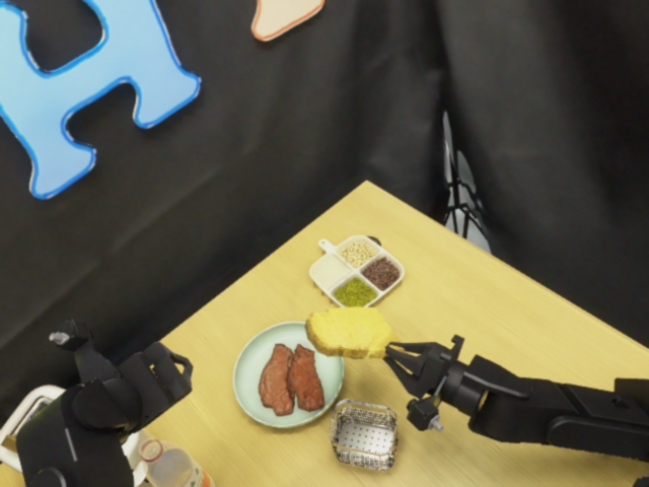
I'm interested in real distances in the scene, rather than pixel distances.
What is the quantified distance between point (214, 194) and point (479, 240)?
4.101 ft

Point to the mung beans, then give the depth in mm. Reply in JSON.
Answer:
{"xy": [355, 288], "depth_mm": 1108}

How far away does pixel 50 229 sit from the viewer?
954 mm

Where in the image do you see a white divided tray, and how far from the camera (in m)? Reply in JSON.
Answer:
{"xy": [335, 250], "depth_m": 1.178}

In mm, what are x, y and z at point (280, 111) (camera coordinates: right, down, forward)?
(-95, -286, 1173)

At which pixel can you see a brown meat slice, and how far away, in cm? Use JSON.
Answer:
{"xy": [276, 381], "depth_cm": 100.2}

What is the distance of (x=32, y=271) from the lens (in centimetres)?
95.5

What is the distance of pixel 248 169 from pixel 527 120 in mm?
682

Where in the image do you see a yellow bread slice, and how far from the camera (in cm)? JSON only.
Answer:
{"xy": [364, 330], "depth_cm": 76.4}

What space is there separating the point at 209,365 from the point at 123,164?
0.415 meters

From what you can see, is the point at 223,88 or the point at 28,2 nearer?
the point at 28,2

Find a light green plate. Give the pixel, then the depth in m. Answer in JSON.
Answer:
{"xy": [295, 336], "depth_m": 1.065}

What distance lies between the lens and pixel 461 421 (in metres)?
0.923

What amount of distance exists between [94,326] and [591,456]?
923mm

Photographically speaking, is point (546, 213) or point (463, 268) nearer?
point (463, 268)

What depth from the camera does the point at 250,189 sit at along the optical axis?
4.001 feet

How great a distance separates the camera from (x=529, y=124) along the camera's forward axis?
1316 mm

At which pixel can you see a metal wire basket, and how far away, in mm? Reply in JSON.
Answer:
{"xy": [375, 439], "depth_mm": 910}

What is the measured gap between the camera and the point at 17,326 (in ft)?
3.140

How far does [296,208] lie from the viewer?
4.389ft

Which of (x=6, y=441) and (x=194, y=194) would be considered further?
(x=194, y=194)

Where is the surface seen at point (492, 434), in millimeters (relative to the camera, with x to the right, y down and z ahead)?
(206, 234, 666)

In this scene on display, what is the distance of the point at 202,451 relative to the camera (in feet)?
3.125
